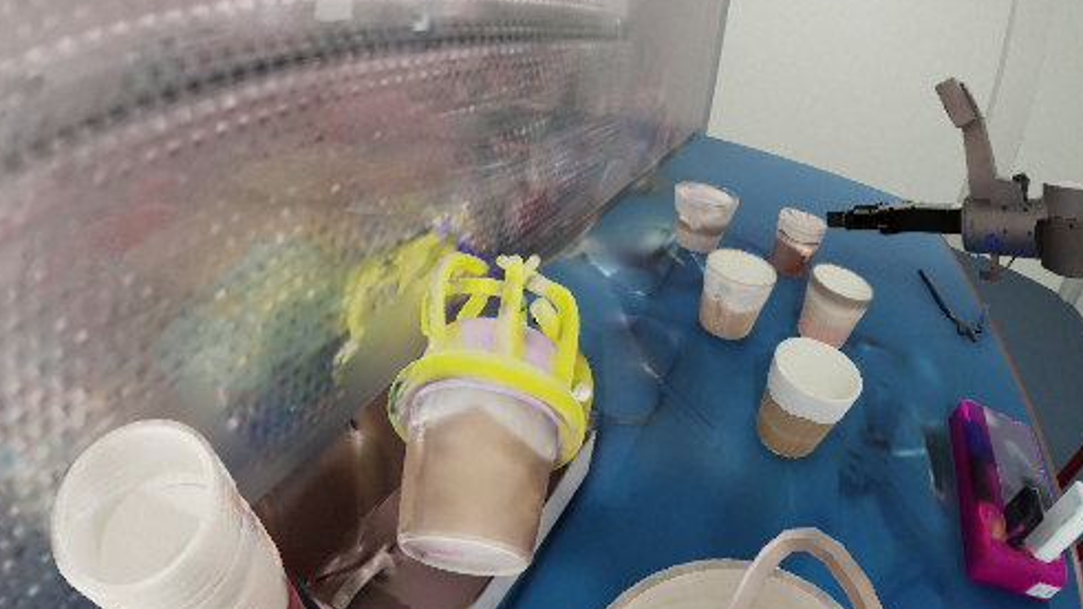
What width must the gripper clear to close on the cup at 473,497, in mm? 92
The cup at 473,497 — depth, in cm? 17.5
